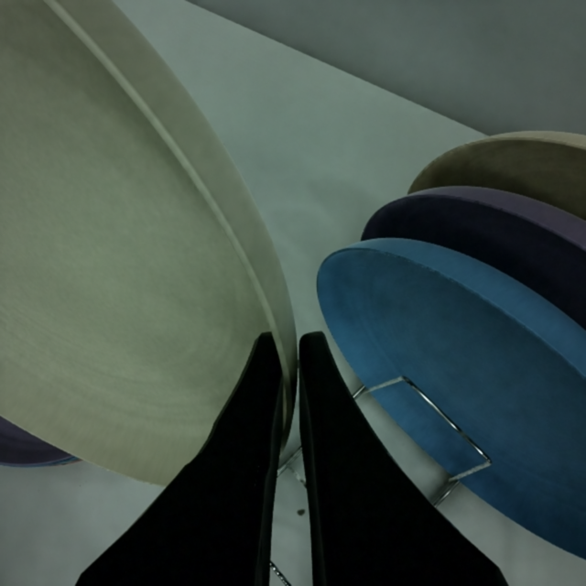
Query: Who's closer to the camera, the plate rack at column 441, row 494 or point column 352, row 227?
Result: The plate rack at column 441, row 494
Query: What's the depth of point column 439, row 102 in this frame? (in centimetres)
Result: 42.0 cm
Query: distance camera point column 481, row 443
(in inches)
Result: 12.3 in
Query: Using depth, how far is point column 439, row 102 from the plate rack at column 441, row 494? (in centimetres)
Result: 31.1 cm
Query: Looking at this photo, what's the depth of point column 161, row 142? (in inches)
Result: 4.2 in
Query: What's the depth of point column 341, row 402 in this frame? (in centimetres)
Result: 9.0 cm
